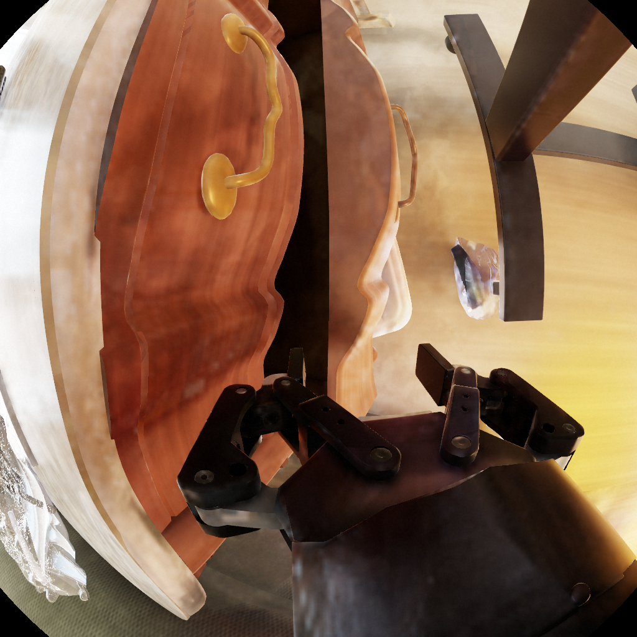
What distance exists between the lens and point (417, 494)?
0.204 feet

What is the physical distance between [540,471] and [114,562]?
0.211m

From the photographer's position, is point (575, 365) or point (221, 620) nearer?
point (221, 620)

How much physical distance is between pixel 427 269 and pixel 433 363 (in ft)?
1.379

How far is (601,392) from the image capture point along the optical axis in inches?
16.42

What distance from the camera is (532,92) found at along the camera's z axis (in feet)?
0.541

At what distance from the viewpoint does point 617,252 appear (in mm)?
361

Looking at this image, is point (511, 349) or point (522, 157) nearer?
point (522, 157)

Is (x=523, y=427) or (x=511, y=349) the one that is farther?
(x=511, y=349)

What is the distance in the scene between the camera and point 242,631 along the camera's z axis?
9.0 centimetres

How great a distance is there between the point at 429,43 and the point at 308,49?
44.4 cm

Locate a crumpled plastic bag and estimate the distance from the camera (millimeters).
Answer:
(479,263), 444 millimeters

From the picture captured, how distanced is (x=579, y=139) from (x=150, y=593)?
29.34 inches

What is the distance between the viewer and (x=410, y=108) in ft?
1.502

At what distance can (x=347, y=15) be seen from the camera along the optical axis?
0.422ft

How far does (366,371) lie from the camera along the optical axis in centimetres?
25.2

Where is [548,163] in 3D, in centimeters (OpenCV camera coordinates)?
(46.4, -31.2, 38.6)

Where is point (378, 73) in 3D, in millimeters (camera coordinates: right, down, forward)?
(40, -161, 138)
